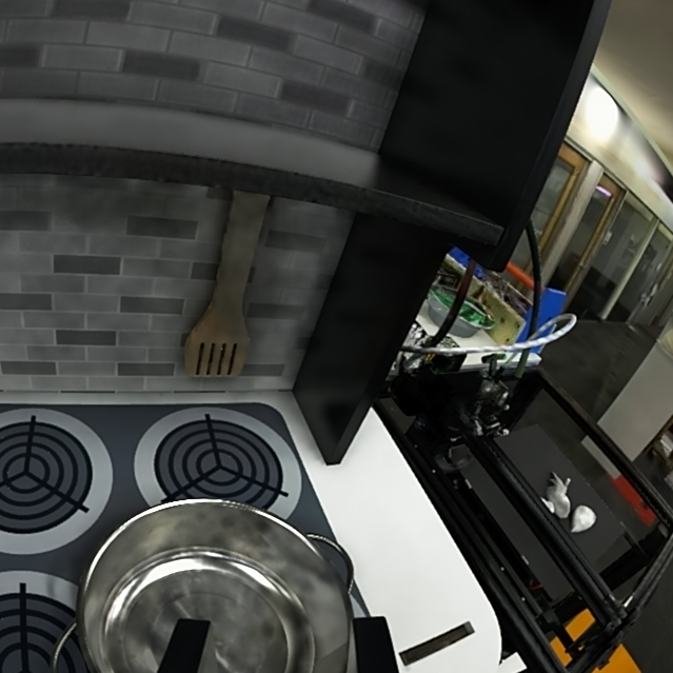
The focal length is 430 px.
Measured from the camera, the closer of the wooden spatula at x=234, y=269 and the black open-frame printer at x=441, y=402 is the wooden spatula.
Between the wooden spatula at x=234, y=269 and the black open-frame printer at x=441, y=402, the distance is 25.9 cm.
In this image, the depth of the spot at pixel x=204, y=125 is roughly 16.9 cm.
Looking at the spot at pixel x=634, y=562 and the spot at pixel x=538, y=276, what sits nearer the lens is the spot at pixel x=538, y=276.
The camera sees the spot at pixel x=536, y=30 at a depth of 15.1 cm.
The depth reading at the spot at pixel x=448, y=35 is 20.3 cm.
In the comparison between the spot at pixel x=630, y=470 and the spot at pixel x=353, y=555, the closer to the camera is the spot at pixel x=353, y=555.
